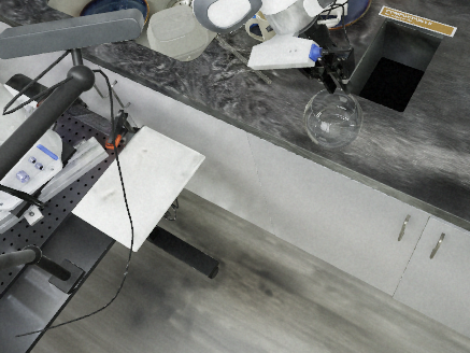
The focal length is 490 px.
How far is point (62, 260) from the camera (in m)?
1.117
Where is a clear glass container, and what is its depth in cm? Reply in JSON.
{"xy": [331, 122], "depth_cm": 107.8}
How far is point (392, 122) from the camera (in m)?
1.068
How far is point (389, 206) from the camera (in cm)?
107.7
